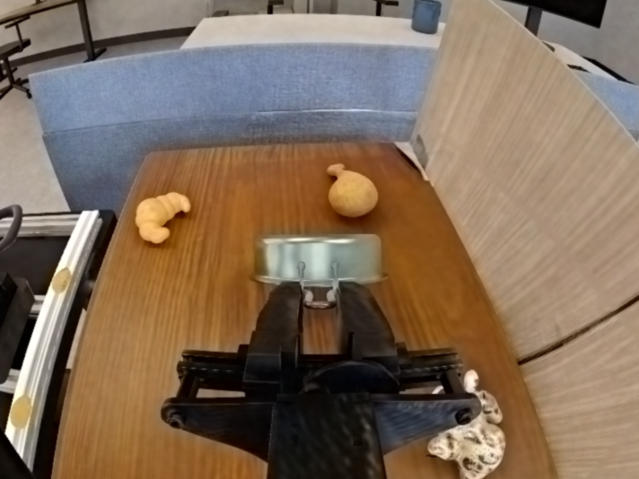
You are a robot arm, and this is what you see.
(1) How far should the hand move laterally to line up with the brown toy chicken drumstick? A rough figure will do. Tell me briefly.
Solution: It's 0.04 meters right.
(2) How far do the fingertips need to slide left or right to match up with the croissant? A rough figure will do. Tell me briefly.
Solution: Estimate: 0.14 meters left.
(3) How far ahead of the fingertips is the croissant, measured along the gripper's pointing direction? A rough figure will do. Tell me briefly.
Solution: Around 0.19 meters to go.
